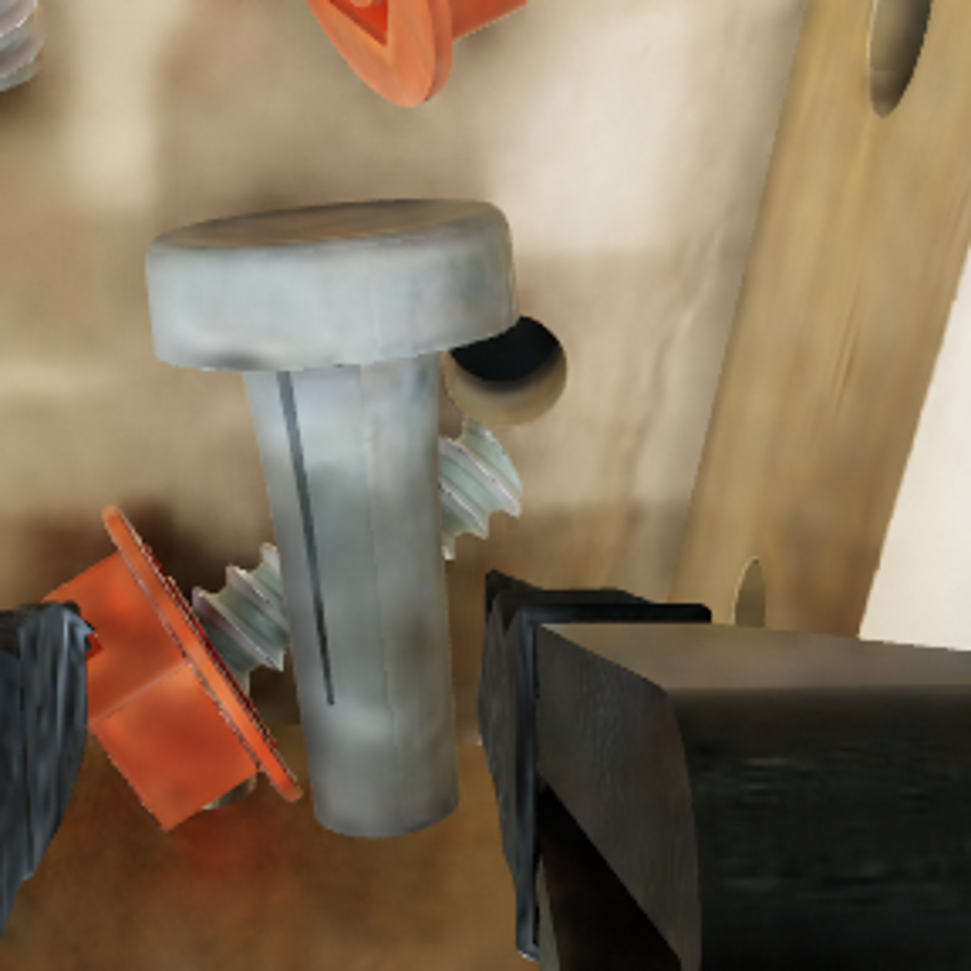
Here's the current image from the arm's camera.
Tell me whether the red plastic screw seen at <146, 726> is above or below the gripper axis in the wrist view, and how far. Answer in inches. Number only. Positive means up.
=> -0.6
How far must the arm move sideways so the gripper is aligned with the red plastic screw seen at <146, 726> in inches? Number only. Use signs: + is right.
=> -0.6
fingers -> the toy peg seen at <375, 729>: lateral, vertical, depth in inches? Number only. Use signs: + is right and up and forward.
=> [0.2, -0.6, 0.5]
Looking at the image, how far left or right of the fingertips is the spot at <136, 743> in inches? Number only. Count right as positive.
=> -0.6
how far till the fingertips are even with the red plastic screw seen at <146, 726>
Answer in inches. Number only.
=> 0.5
TCP to the spot at <743, 409>, side/vertical/depth components in inches? Number only. Positive means right and up and forward.
=> [1.6, 0.4, 1.2]
In the hand cam, gripper up or down to aim squarely at the spot at <136, 743>?
=> down
How far is the spot at <136, 743> in front of your fingers, counting only the gripper's forward direction in inches? Number only.
=> 0.5
